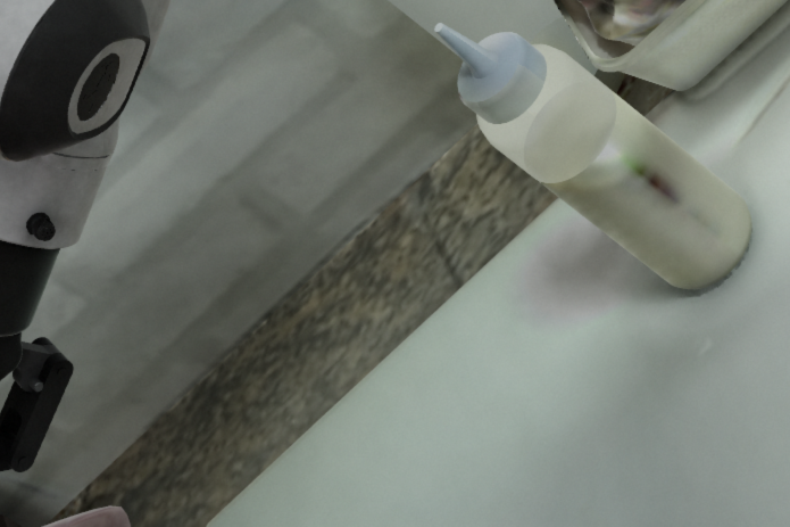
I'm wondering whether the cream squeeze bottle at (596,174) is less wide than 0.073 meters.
Yes
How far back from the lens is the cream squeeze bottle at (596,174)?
2.12 meters
